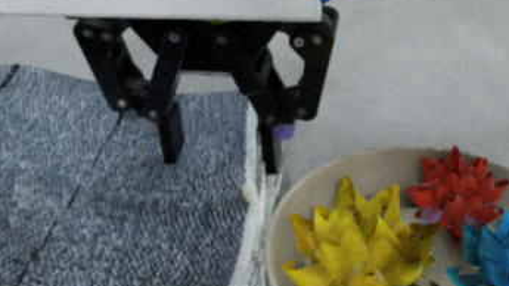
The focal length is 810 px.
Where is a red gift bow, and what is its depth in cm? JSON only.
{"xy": [441, 199], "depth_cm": 39.2}
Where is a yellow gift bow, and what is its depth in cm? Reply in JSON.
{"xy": [381, 283], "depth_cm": 33.6}
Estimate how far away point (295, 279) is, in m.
0.355
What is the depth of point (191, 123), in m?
0.503
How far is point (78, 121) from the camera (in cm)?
48.7
